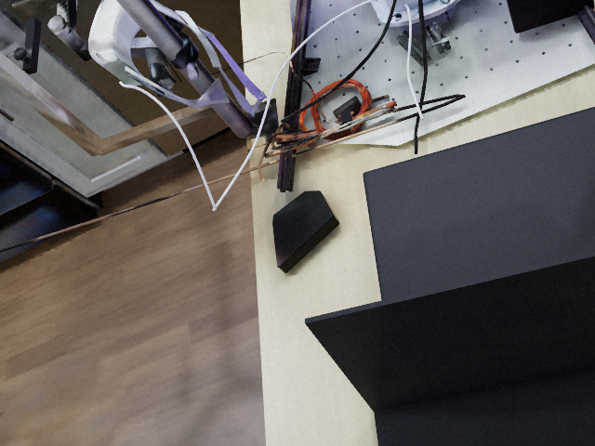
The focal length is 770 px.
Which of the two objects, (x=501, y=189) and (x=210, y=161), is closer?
(x=501, y=189)

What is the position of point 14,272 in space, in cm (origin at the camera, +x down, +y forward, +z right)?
(15.7, 243.6, -89.1)

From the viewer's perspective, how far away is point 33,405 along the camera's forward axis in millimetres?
2205

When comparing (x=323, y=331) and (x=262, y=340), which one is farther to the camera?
(x=262, y=340)

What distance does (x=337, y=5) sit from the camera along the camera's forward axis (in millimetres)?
1364

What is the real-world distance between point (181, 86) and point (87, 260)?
674 mm

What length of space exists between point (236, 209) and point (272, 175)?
36.75 inches

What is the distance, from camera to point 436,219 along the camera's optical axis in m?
1.031

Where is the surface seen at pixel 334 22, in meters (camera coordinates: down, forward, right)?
(-0.354, 1.350, 0.065)

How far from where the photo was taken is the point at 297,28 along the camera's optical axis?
1349mm

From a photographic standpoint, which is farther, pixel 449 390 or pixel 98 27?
pixel 98 27

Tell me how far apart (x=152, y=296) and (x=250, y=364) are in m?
0.391

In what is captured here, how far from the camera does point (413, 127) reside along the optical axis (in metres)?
1.197

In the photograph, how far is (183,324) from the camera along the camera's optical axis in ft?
6.944

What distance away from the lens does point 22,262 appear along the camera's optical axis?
2.439m

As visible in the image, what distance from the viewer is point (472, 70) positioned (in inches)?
47.18

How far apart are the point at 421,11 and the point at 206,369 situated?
4.022 feet
